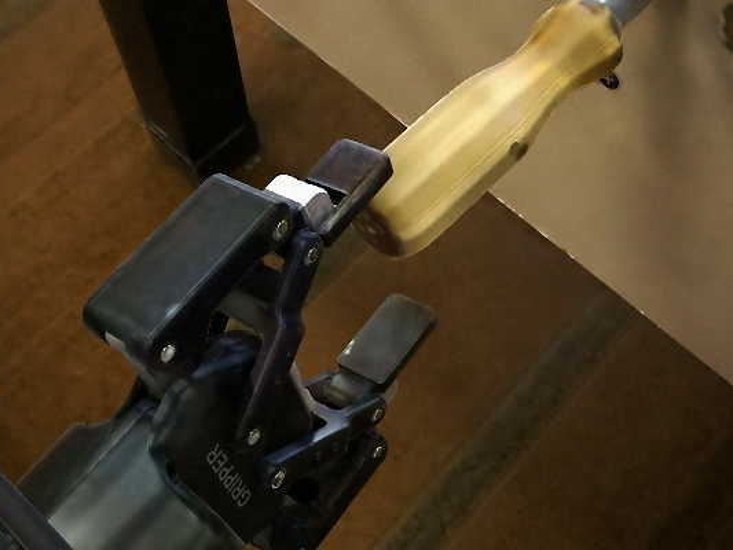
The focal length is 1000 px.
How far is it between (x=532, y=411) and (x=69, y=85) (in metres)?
0.779

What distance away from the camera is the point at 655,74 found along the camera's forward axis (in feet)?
1.508

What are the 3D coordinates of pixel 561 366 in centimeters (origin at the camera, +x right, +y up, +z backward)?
(23.5, -11.0, -120.3)

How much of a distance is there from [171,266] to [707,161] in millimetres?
303

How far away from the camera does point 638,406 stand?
1.180 meters

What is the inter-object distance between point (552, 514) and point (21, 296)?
70.0cm

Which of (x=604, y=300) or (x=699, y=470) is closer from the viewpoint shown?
(x=699, y=470)

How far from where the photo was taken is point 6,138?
1361 millimetres

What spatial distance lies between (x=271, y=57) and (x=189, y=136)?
265 millimetres

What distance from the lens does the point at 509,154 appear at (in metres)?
0.359

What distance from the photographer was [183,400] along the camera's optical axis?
0.906ft

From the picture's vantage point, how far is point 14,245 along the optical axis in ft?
4.222

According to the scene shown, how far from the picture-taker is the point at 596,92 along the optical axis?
50.1cm

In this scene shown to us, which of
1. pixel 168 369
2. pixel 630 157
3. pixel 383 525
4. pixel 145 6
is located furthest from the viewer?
pixel 383 525

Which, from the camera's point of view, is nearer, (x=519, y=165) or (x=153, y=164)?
(x=519, y=165)

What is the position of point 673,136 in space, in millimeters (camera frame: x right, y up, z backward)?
(147, 66, -480)

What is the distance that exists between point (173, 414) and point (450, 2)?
0.340 metres

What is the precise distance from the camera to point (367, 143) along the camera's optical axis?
1.349m

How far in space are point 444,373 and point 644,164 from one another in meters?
0.712

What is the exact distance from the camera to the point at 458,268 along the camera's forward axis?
4.144 feet

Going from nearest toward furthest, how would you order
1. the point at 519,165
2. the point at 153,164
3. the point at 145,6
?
the point at 519,165 < the point at 145,6 < the point at 153,164

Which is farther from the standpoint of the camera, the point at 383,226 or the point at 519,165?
the point at 519,165

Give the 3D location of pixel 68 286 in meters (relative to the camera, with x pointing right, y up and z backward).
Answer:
(-0.377, -0.015, -1.259)
